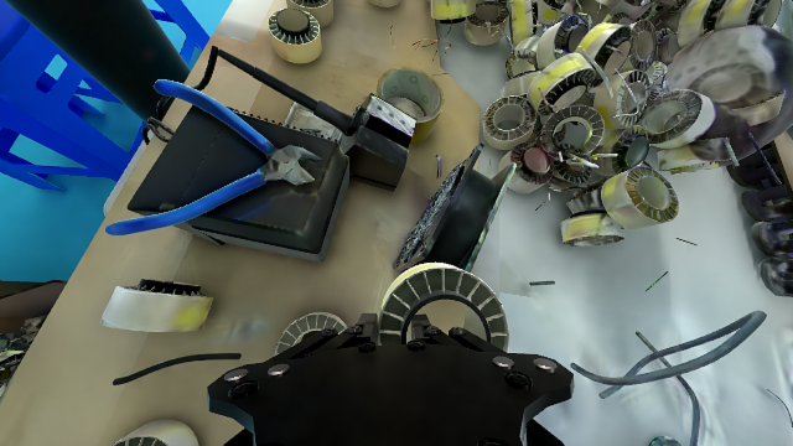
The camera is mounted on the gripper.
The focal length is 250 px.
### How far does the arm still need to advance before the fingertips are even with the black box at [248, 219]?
66 mm ahead.

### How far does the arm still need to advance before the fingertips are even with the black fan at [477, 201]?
66 mm ahead.

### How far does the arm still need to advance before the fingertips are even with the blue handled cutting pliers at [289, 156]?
76 mm ahead.

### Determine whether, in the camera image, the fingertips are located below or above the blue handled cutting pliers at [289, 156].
In the camera image, the fingertips are below the blue handled cutting pliers at [289, 156].

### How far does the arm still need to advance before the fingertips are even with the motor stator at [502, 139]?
199 mm ahead.

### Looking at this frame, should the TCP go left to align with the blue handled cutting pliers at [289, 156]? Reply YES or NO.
YES

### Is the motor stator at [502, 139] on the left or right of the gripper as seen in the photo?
Hmm, right.

